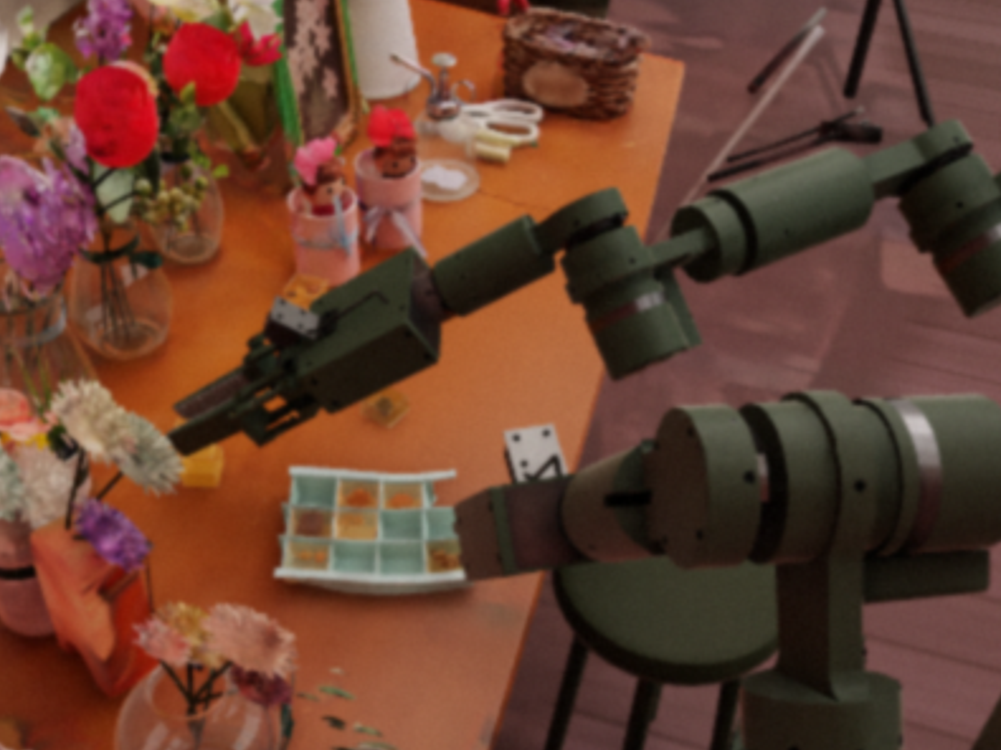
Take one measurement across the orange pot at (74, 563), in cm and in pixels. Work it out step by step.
Physical span: about 6.8 cm
Edges: (38, 528), (151, 543)
Span in the image = sqrt((151 - 38)^2 + (543 - 528)^2) = 114 px
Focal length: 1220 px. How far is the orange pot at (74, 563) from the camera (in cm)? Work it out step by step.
Distance = focal length * physical span / span in the image = 1220 * 6.8 / 114 = 72.8 cm
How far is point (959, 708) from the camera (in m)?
1.75
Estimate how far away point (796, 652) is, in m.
0.43
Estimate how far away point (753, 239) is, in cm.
83.0
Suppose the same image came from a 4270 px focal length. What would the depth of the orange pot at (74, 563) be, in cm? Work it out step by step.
Distance = focal length * physical span / span in the image = 4270 * 6.8 / 114 = 254.7 cm
